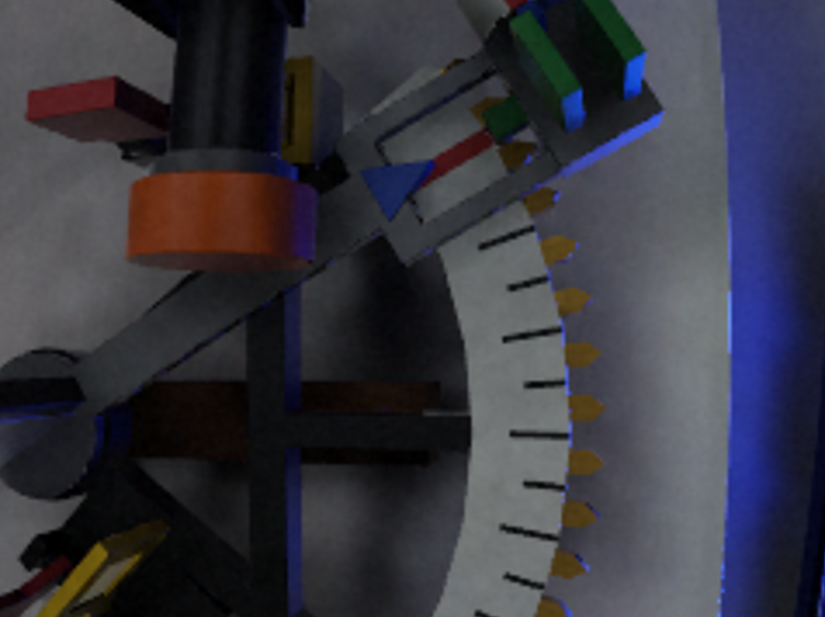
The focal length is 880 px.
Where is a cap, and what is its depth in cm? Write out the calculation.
Location: (265, 220)
Edge pixels: (128, 221), (314, 221)
Apparent span = 314 - 128 = 186 px
Real span ≈ 3.1 cm
Distance from the camera = focal length * real span / apparent span = 880 * 3.1 / 186 = 14.7 cm
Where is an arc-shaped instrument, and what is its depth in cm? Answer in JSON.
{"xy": [164, 577], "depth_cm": 17.9}
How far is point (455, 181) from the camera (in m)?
0.161
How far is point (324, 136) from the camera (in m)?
0.168
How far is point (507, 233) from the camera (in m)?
0.160
